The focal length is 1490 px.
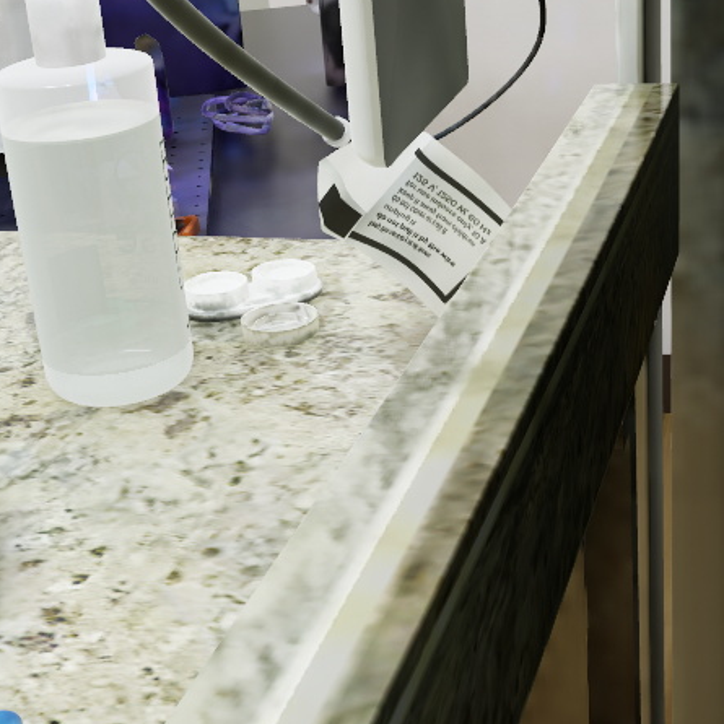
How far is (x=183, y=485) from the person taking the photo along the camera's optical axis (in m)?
0.504

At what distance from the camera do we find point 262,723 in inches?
10.27

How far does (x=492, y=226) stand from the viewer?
0.604m

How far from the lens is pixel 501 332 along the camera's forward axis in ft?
1.333

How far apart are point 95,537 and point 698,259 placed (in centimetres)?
35.8

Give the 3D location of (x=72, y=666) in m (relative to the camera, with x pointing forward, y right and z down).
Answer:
(0.414, -0.080, 0.084)

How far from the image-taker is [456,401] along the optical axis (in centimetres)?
37.0

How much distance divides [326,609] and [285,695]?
0.027 m

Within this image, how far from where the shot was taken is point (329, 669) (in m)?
0.273

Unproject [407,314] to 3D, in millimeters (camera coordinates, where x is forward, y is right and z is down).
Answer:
(625, 19, -20)

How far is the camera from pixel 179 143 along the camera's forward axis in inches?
51.37

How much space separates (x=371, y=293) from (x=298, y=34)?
1177mm

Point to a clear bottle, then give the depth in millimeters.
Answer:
(52, 103), 512 millimeters

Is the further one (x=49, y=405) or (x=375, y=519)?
(x=49, y=405)

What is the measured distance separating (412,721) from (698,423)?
1.631ft

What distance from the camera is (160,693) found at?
39.9 cm
